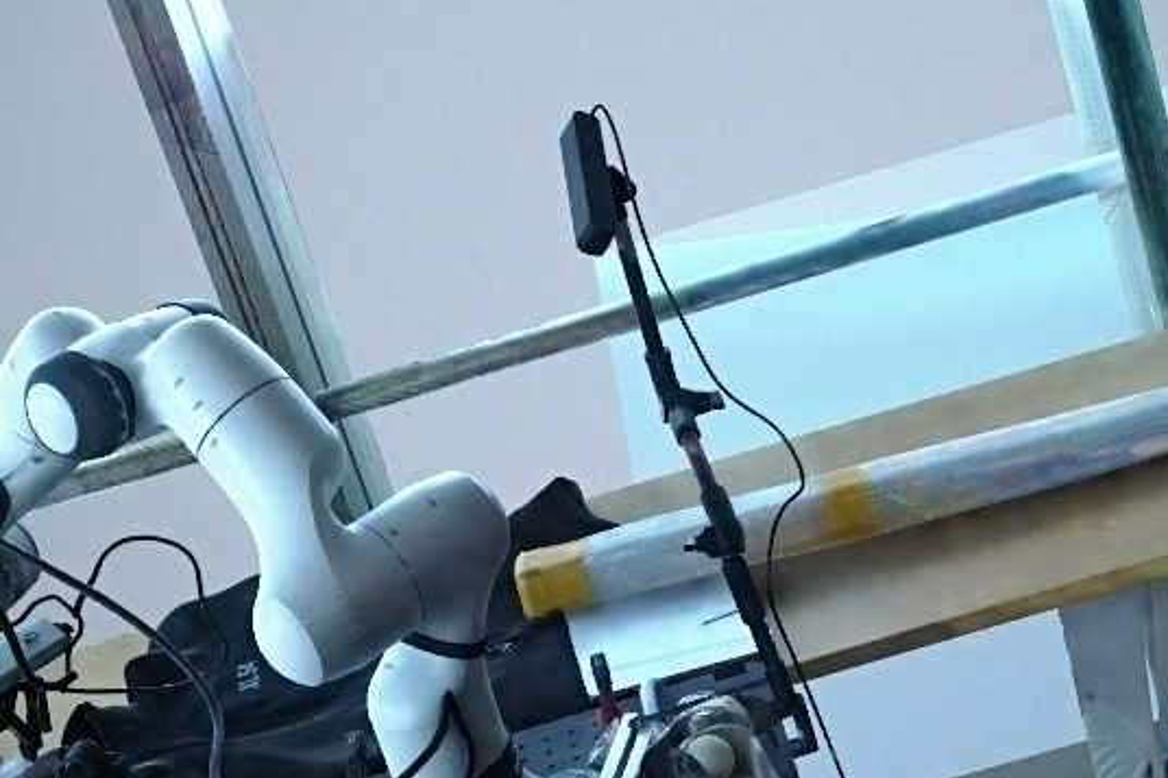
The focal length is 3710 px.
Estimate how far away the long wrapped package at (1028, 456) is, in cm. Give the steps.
True size ≈ 7.3 cm
Edges: (1020, 425), (1037, 490)
Size in the image = √((1037 − 1020)² + (490 − 425)²) = 67 px
Depth = focal length × true size ÷ size in the image = 3710 × 7.3 ÷ 67 = 404.2 cm
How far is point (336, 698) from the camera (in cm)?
395.2
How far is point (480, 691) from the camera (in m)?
3.31
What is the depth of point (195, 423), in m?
3.30
